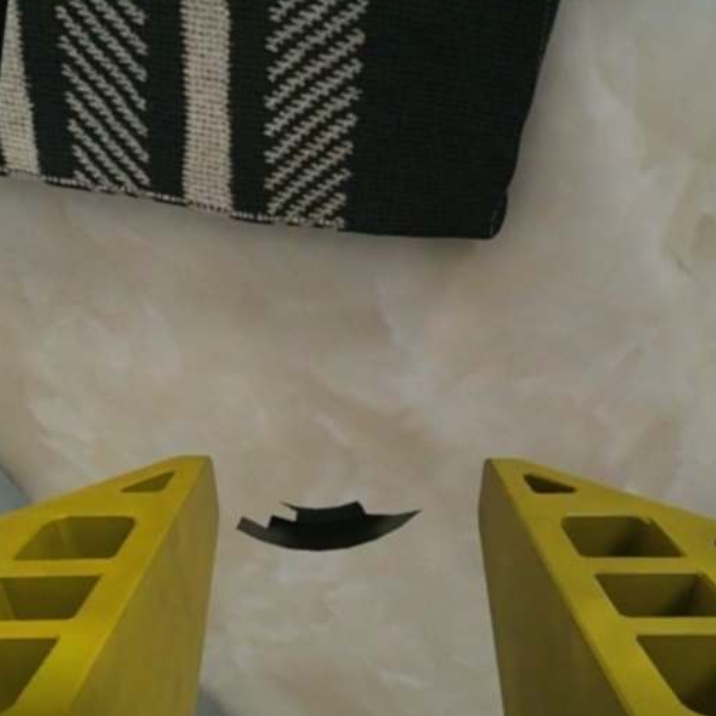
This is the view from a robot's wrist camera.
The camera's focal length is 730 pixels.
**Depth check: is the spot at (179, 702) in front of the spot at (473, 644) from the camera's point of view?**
Yes

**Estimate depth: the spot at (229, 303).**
7.5 inches

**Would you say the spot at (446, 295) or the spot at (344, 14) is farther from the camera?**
The spot at (446, 295)

